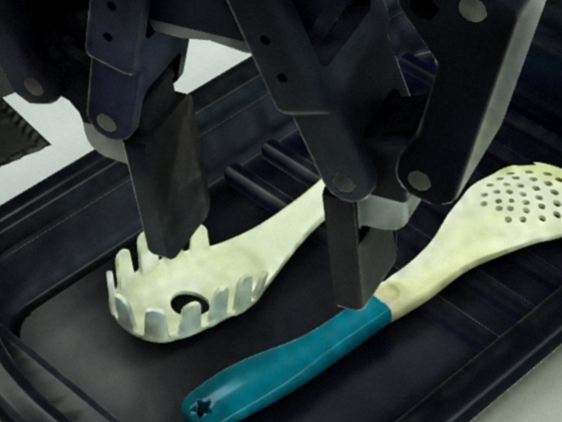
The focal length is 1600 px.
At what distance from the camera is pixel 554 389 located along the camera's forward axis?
0.463 m

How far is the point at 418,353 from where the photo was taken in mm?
470

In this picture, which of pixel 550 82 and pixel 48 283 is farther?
pixel 550 82

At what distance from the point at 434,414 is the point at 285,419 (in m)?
0.052

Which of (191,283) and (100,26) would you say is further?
(191,283)

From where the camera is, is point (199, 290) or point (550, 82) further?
point (550, 82)

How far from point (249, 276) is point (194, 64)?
0.135 meters

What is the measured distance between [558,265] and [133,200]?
0.440ft

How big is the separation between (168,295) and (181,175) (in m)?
0.103

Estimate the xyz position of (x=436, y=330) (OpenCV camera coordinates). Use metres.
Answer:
(0.046, 0.036, 0.477)

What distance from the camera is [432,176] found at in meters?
0.325

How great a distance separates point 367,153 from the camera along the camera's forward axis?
1.099ft

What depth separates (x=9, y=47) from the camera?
0.360m

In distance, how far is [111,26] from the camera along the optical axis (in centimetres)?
33.4

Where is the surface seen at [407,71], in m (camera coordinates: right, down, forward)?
(0.045, -0.050, 0.571)

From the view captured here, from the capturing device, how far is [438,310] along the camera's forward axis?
480 millimetres

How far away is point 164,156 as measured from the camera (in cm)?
37.6
